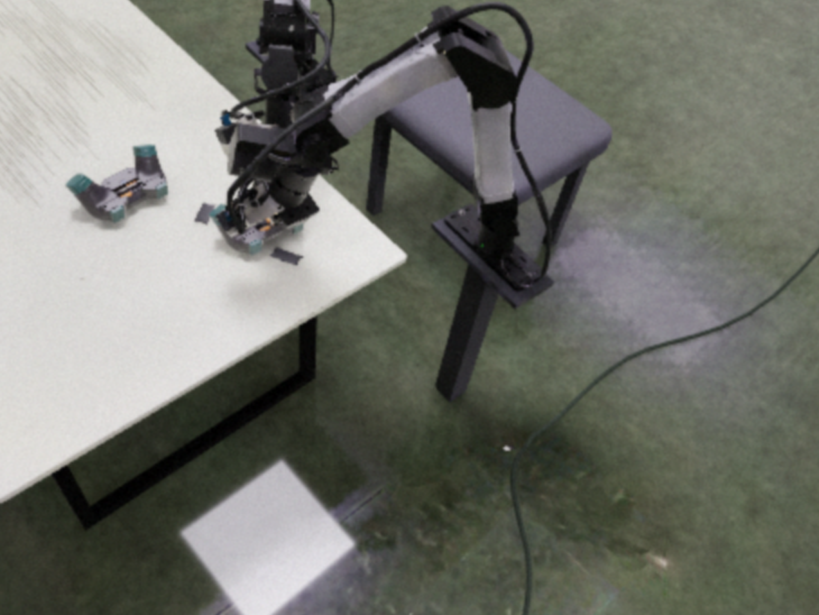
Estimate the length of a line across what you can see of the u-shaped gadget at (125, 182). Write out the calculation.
Actual size ~ 14.3 cm
Opposite edges: (81, 205), (160, 166)
Size in the image = sqrt((160 - 81)**2 + (205 - 166)**2) = 88 px
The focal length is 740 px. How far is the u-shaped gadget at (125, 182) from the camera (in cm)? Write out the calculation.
Distance from the camera = focal length * actual size / size in the image = 740 * 14.3 / 88 = 120.2 cm
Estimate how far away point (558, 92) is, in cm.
174.0
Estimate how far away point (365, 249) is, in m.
1.28
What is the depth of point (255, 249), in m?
1.22
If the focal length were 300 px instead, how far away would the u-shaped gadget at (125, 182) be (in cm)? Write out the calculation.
Distance from the camera = focal length * actual size / size in the image = 300 * 14.3 / 88 = 48.8 cm
